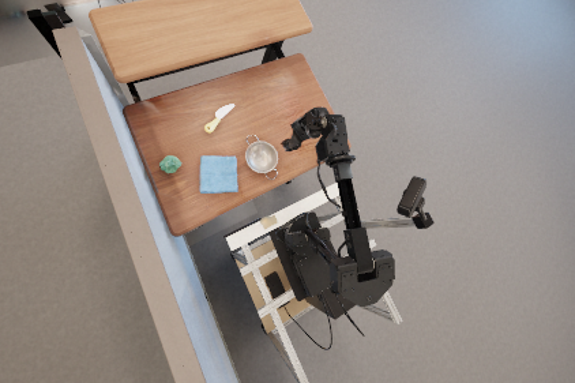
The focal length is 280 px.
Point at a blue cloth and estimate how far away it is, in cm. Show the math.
Location: (220, 173)
Edges: (218, 155), (218, 193)
Span in pixels = 193 - 155 = 38 px
Physical span ≈ 10.9 cm
Depth = focal length · physical span / span in pixels = 280 · 10.9 / 38 = 80.3 cm
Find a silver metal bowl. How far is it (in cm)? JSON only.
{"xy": [263, 156], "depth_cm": 85.3}
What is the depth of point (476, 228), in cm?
174.3
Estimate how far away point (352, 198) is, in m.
0.471
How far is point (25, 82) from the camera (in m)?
1.281
